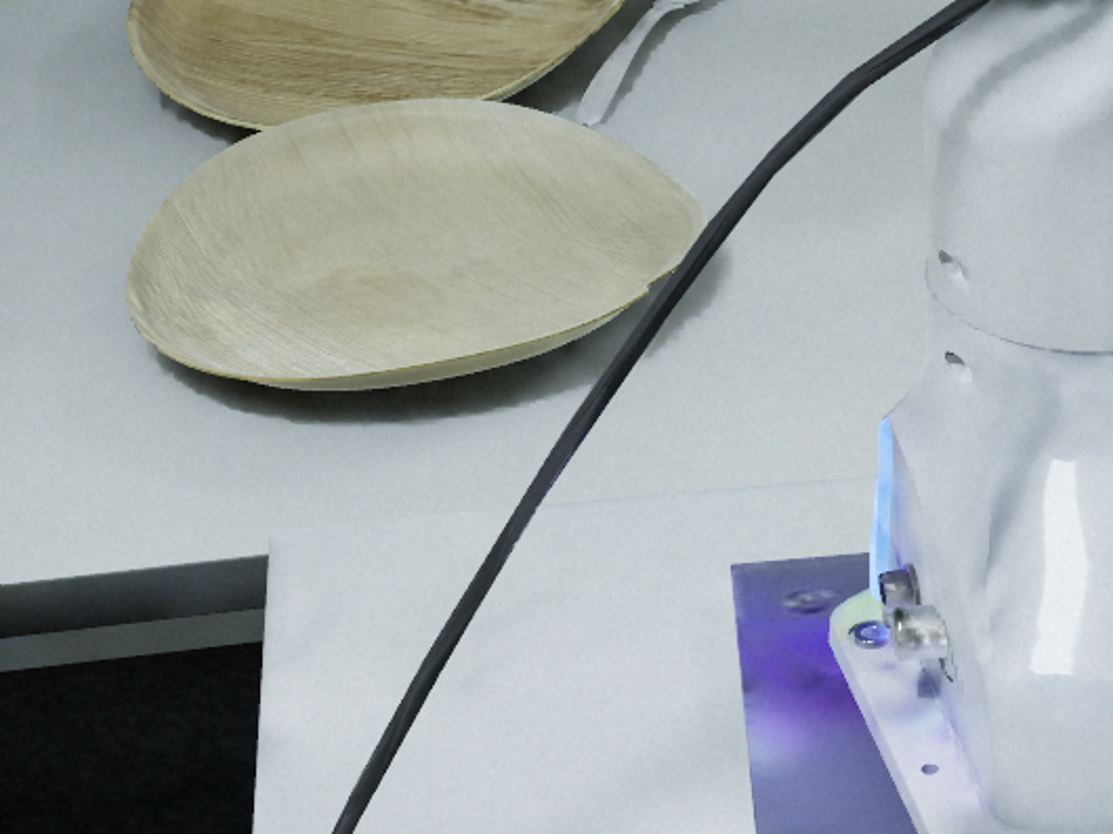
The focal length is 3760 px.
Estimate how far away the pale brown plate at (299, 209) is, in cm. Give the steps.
Actual span ≈ 24.9 cm
Opposite edges: (126, 281), (701, 199)
Span in the image = √((701 − 126)² + (281 − 199)²) = 581 px
Distance from the camera = focal length × actual span ÷ span in the image = 3760 × 24.9 ÷ 581 = 161.1 cm
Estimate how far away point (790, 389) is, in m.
1.544
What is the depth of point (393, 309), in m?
1.604
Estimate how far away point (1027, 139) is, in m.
1.145
